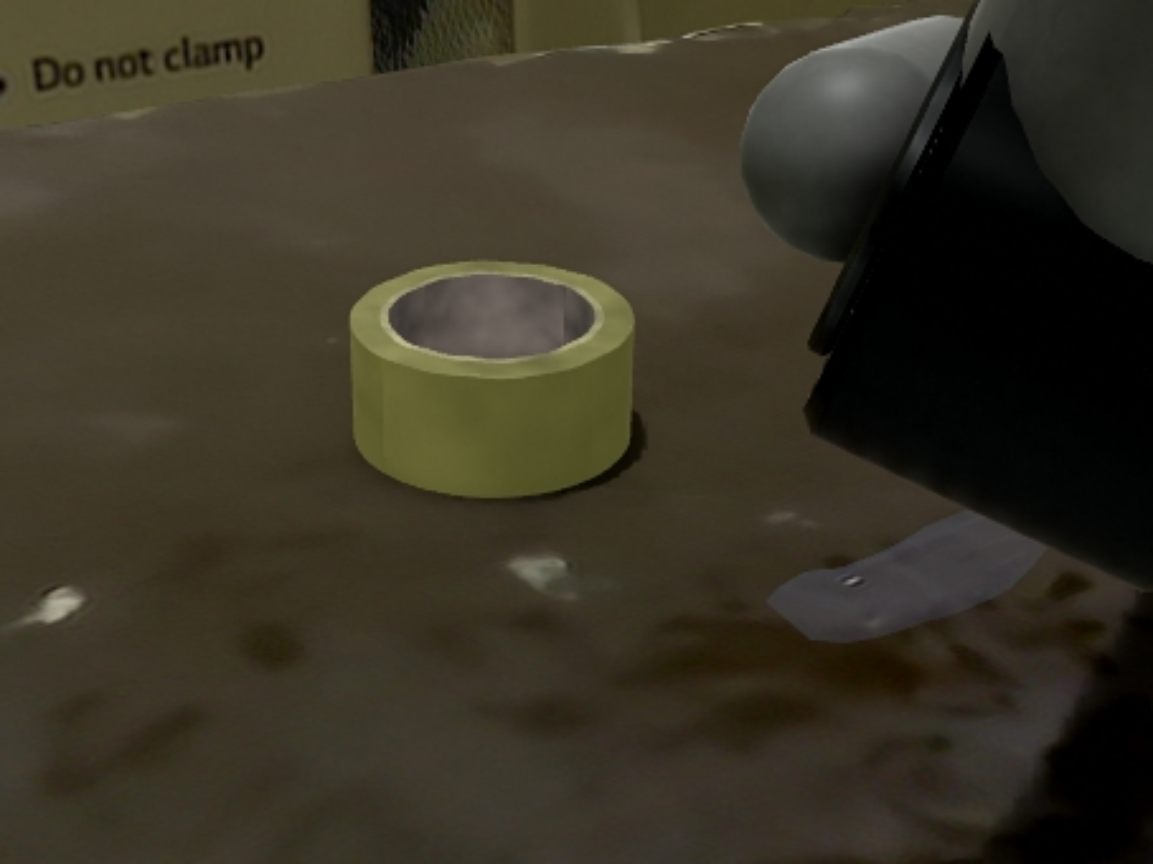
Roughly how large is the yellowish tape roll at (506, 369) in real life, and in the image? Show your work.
Physical span ≈ 9.8 cm
Edge pixels: (353, 379), (631, 379)
Span in pixels = 631 - 353 = 278 px
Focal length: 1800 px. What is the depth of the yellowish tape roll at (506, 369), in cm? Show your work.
Depth = focal length · physical span / span in pixels = 1800 · 9.8 / 278 = 63.5 cm
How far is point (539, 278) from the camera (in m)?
0.675
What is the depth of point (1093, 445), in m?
0.254
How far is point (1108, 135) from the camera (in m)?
0.238
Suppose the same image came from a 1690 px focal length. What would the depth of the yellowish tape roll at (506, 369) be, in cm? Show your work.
Depth = focal length · physical span / span in pixels = 1690 · 9.8 / 278 = 59.6 cm
